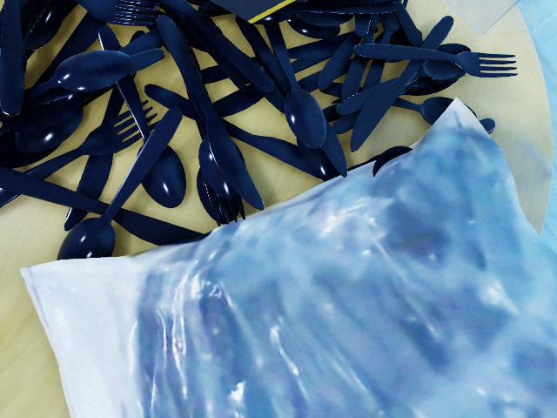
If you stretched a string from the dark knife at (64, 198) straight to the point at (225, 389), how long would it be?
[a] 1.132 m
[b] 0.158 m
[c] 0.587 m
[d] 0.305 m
b
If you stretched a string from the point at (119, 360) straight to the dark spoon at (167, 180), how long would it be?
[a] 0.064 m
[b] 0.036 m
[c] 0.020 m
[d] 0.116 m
d
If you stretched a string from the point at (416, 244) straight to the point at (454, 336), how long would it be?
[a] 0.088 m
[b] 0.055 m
b
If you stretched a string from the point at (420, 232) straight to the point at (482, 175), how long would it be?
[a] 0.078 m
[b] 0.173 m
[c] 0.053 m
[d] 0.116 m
a
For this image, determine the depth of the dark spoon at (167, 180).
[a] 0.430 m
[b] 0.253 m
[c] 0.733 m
b
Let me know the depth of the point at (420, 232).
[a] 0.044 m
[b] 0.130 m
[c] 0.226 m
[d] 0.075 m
c
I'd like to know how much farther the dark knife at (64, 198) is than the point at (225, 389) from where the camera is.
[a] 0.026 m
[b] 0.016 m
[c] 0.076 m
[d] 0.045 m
d
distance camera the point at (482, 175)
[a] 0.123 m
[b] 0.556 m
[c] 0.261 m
c
